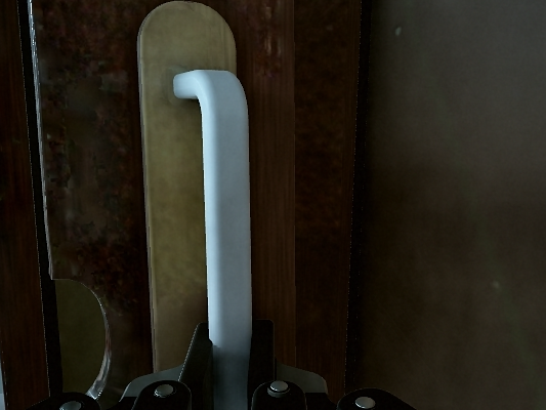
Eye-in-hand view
The point at (25, 210) further away than the point at (406, 227)? Write 1 for yes and 0 for no. -> 0
Can you tell how far the point at (532, 189) is from the camera, in inches? Digits only. -> 9.1
Can you tell how far the point at (177, 372) is from the camera, in inches? Digits only. -> 5.3
How long would a straight line from the point at (108, 58) to the point at (532, 189) be, in inches? Digits only. -> 7.1
Quick check: how far is the point at (177, 372) from the point at (136, 113), in inches? Digits only. -> 3.0
Could you check which is nearer to the camera, the point at (108, 58) or the point at (286, 202)? -> point at (108, 58)
